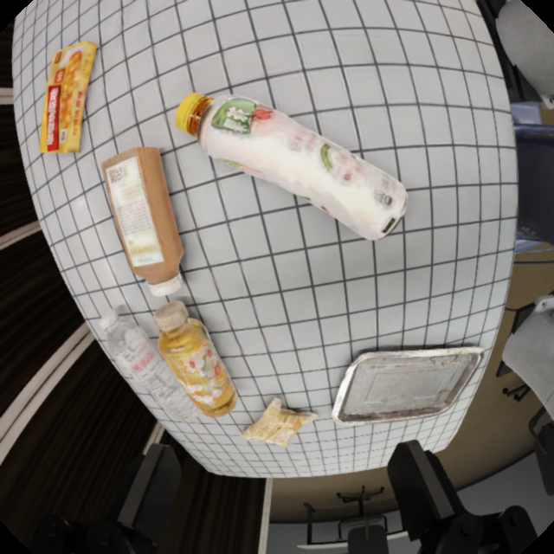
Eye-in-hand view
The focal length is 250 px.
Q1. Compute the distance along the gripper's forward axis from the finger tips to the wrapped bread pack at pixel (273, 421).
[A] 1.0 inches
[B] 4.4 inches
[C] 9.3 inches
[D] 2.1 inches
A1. [C]

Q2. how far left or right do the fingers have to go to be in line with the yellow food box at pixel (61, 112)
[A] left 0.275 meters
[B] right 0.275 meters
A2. [A]

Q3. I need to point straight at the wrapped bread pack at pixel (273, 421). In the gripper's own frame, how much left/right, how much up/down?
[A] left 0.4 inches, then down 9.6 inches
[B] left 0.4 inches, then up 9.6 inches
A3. [A]

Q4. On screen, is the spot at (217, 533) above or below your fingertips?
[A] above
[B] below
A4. [B]

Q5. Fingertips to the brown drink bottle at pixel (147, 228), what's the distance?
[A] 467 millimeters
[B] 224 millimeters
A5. [B]

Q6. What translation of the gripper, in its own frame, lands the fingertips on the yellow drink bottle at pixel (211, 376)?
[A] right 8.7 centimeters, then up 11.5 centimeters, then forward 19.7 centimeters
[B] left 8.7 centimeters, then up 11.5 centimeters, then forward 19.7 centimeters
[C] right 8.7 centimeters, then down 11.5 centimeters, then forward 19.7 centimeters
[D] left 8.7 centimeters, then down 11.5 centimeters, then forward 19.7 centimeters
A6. [D]

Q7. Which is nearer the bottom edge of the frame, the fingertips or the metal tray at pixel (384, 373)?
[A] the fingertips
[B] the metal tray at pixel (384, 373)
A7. [A]

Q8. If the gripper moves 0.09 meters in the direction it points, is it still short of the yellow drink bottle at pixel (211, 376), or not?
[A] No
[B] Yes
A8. [B]

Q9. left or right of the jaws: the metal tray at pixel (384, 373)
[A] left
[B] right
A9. [B]

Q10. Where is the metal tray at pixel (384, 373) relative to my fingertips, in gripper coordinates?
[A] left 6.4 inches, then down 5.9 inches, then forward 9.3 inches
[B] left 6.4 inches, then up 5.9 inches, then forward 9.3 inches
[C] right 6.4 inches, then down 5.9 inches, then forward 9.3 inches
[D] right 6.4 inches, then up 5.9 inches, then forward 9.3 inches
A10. [C]

